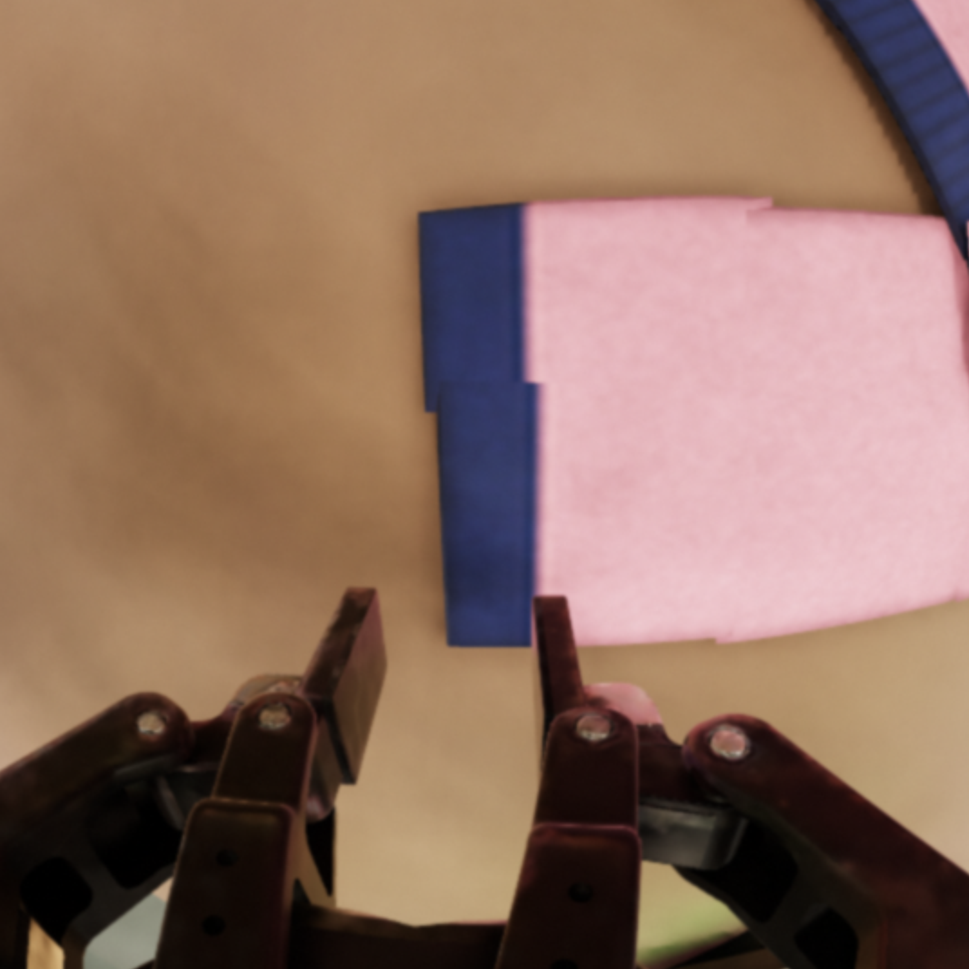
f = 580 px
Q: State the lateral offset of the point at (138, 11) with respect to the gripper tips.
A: My estimate is 9.2 cm left.
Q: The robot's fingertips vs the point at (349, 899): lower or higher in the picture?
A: The robot's fingertips are higher in the picture.
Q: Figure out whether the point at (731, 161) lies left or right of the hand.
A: Going by the photo, right.
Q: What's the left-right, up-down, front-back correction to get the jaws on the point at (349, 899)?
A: About 5.9 cm left, 17.5 cm down and 2.9 cm forward.
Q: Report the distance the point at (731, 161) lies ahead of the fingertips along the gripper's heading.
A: Still 3.0 cm.
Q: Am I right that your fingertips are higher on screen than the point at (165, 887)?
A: Yes.
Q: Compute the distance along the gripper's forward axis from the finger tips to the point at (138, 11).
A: Something like 2.8 cm.
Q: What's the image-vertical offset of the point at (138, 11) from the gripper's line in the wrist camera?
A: You need 15.5 cm up.
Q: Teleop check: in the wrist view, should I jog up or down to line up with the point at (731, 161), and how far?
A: Just 10.3 cm up.
